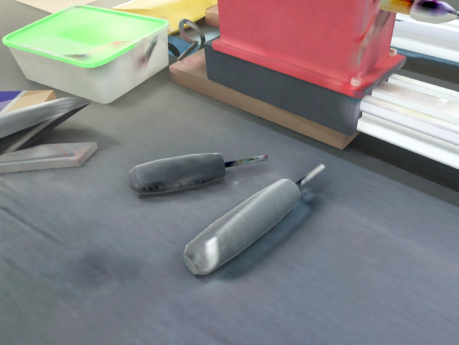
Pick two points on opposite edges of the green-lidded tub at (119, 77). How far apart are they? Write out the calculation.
Physical size ≈ 12.1 cm
Opposite edges: (26, 78), (168, 63)
Size in pixels = sqrt((168 - 26)^2 + (78 - 63)^2) = 143 px
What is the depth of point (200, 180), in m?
0.230
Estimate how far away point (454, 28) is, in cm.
28.7
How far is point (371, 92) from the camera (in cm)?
23.5
